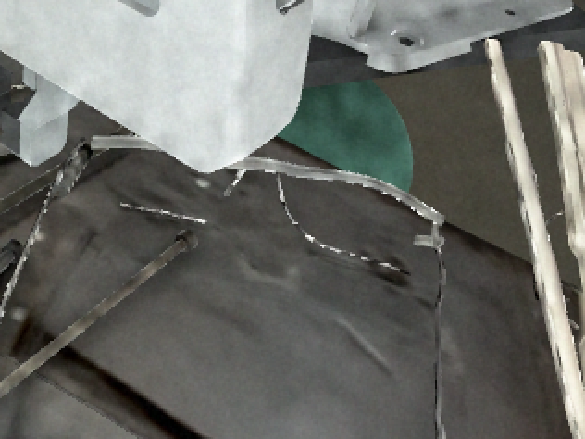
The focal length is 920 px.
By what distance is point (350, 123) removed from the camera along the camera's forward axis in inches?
36.13

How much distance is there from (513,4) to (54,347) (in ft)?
1.120

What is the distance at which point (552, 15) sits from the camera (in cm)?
52.7

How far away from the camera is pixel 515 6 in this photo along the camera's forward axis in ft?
1.712

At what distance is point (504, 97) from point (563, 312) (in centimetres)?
11.2

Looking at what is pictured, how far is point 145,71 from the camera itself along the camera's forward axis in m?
0.236

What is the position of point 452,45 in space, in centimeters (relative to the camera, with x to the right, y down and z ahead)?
(8.1, -8.9, 47.9)

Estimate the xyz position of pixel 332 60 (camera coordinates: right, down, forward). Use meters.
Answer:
(0.019, -0.077, 0.449)

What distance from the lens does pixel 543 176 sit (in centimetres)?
167.6

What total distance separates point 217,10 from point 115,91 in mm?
47

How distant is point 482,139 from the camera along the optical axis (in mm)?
1723

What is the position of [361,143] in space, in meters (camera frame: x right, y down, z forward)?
(0.065, -0.074, 0.899)

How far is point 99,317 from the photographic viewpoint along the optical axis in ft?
1.027

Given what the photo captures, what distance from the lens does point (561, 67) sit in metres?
0.405

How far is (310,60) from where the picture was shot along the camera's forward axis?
0.444 meters

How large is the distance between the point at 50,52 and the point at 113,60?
0.025 metres
